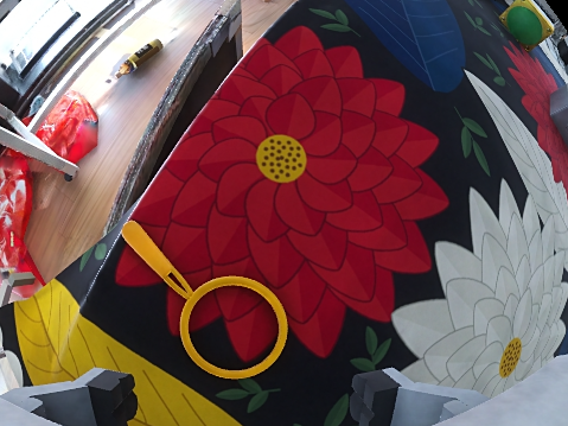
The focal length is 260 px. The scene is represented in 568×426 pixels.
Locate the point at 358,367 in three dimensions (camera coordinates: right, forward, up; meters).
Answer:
(0.048, 0.135, -0.090)

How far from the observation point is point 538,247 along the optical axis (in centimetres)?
17.2

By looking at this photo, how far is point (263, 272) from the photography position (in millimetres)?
137

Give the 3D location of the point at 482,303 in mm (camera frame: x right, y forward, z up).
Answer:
(154, 154, -62)

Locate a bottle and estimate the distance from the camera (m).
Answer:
[134, 63], 0.893 m

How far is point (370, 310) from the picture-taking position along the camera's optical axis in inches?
5.56

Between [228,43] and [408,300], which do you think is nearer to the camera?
[408,300]

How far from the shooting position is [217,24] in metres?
0.252

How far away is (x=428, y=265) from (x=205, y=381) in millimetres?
154

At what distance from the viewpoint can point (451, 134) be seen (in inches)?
6.73

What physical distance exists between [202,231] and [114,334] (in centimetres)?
8.2

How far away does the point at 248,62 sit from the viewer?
15.9 centimetres

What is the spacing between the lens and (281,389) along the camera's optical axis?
127 mm

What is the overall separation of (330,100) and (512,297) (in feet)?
0.715

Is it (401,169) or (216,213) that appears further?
(401,169)

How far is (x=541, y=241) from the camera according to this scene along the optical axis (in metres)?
0.174

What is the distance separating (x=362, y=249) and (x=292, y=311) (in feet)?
0.173
